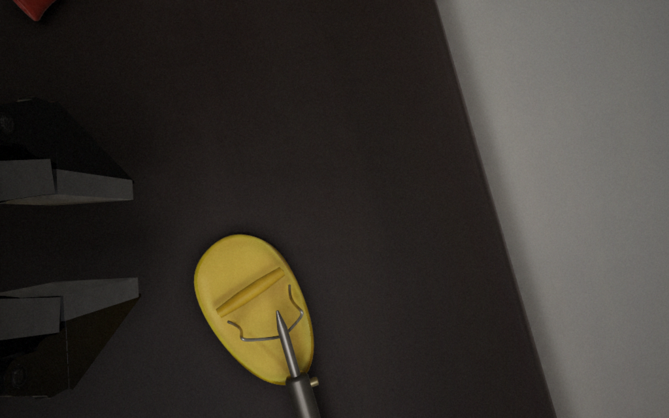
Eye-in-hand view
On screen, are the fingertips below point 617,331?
Nope.
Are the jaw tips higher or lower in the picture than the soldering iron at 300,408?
Higher.
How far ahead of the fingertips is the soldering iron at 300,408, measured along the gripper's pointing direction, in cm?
4.0 cm.
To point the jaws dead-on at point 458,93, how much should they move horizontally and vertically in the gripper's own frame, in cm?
Right 12.6 cm / up 6.8 cm.
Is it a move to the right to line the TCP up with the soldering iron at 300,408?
Yep.
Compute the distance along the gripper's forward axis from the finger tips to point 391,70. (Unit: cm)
9.4 cm.
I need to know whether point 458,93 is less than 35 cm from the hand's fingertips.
Yep.
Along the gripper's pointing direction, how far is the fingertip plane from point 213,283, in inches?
2.3 in.
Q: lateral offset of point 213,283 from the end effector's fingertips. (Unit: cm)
Right 1.8 cm.
